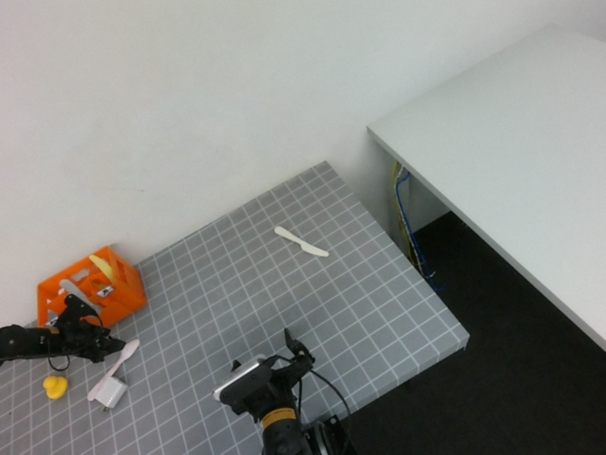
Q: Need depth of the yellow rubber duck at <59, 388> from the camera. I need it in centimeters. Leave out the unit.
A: 84.6
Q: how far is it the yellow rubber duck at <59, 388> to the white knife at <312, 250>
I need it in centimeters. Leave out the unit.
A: 67.7
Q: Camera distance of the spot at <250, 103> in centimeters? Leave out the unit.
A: 87.2
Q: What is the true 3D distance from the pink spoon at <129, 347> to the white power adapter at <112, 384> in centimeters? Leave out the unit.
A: 8.9
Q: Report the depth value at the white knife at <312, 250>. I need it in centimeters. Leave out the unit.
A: 91.0
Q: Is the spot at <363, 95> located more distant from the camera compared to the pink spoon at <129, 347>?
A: yes
